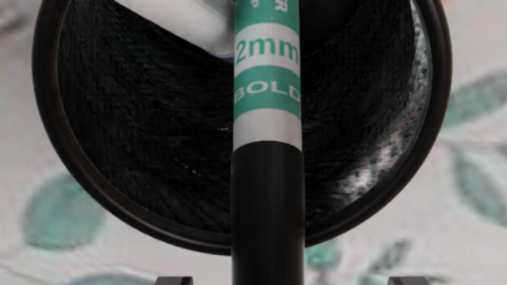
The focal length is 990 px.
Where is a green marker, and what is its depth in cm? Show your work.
Pixel: (274, 97)
Endpoints: (234, 76), (300, 76)
Size in pixels = 300 - 234 = 66 px
Real size ≈ 1.6 cm
Distance = focal length * real size / size in pixels = 990 * 1.6 / 66 = 24.0 cm
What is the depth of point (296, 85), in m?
0.24
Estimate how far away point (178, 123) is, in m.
0.27
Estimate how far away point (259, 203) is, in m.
0.22
